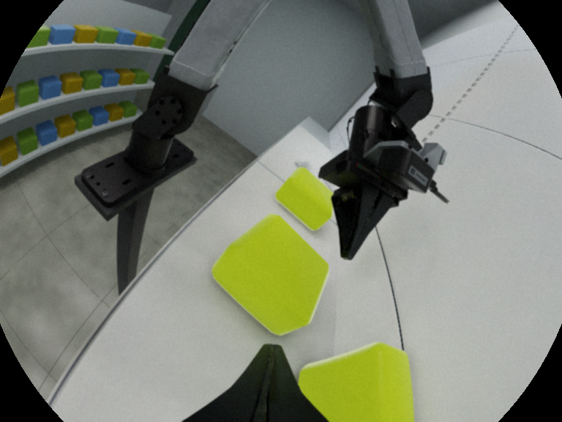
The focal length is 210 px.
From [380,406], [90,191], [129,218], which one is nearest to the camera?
[380,406]

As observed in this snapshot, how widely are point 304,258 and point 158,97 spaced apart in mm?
263

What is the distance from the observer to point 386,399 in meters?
0.103

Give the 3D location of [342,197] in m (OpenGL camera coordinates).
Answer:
(0.072, 0.016, -0.239)

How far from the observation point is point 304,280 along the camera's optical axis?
23.5 cm

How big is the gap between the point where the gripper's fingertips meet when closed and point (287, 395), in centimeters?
3.7

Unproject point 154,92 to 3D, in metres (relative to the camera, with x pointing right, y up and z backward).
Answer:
(-0.139, 0.130, -0.173)

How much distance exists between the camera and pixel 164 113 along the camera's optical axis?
0.607 ft

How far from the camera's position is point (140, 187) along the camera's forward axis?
23.5cm

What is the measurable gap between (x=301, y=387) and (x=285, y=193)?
35.1 centimetres

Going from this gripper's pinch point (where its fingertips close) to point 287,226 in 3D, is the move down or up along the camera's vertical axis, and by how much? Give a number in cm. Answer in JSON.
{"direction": "up", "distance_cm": 3.6}

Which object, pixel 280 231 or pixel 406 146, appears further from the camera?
pixel 280 231

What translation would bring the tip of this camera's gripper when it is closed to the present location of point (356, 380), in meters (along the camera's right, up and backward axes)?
(0.071, -0.094, -0.066)

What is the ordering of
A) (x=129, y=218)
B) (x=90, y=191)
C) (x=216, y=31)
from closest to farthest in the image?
1. (x=216, y=31)
2. (x=90, y=191)
3. (x=129, y=218)

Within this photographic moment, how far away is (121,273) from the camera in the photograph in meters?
0.429

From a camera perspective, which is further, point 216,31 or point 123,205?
point 123,205

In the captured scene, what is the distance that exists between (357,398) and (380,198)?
19.7 centimetres

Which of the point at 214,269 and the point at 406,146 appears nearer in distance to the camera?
the point at 406,146

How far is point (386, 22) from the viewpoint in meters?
0.143

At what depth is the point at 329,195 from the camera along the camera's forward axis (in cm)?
49.0

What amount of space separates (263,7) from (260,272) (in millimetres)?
283

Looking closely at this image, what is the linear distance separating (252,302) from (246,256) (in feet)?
0.178

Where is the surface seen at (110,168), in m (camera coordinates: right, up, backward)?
(-0.226, 0.057, -0.207)

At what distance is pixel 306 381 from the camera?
0.584ft

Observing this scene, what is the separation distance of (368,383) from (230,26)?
35.5cm

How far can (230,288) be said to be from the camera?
222 mm

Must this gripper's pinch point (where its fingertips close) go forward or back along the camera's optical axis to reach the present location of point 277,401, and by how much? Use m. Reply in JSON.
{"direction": "back", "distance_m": 0.036}
